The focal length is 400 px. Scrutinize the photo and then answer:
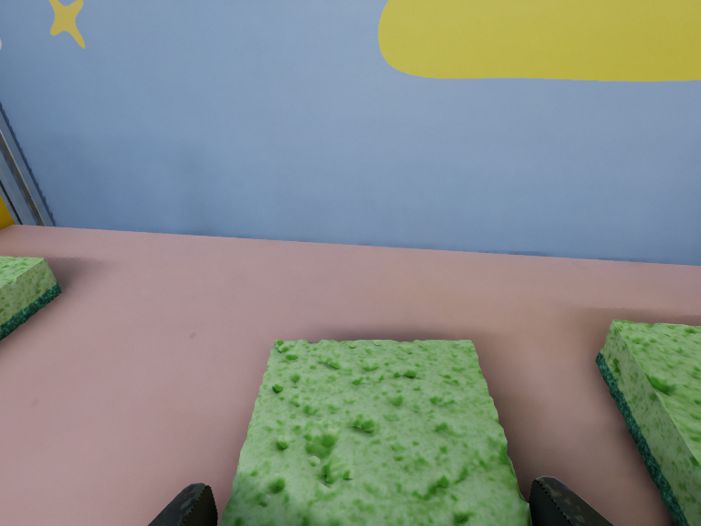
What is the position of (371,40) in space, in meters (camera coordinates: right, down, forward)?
(0.015, -0.163, 0.293)

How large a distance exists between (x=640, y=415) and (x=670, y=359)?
2.1cm

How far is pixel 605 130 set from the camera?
0.887 feet

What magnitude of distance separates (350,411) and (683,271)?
0.198 metres

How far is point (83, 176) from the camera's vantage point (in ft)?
1.578

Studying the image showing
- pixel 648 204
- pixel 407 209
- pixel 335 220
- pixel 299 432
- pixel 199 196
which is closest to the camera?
pixel 299 432

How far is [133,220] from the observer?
0.487m

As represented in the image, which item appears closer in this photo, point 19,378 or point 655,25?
point 19,378

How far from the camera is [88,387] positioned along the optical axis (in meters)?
0.151

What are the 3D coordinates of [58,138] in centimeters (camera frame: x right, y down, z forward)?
(-34.1, -14.5, 46.3)

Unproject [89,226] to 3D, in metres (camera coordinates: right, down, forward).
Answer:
(-0.344, -0.049, 0.525)

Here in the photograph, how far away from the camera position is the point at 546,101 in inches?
10.79

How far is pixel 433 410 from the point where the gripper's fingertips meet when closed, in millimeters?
29

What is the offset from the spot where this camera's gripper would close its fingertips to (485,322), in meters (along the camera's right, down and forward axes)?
(0.053, -0.029, 0.083)

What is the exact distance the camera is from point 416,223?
1.161ft

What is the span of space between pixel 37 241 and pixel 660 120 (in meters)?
0.409

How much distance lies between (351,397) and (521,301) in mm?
109

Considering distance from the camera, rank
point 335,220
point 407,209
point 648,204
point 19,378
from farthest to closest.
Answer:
point 335,220 → point 407,209 → point 648,204 → point 19,378

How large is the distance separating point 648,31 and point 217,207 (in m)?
0.379

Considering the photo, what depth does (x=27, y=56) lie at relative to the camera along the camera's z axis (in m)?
0.419

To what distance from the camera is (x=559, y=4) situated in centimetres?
24.6

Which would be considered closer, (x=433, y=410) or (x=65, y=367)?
(x=433, y=410)

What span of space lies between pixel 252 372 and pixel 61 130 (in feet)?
1.516

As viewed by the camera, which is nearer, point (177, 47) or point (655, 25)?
point (655, 25)

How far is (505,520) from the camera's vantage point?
8.7 cm

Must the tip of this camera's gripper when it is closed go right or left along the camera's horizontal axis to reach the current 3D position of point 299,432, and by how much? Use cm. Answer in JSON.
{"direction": "left", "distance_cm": 2.0}
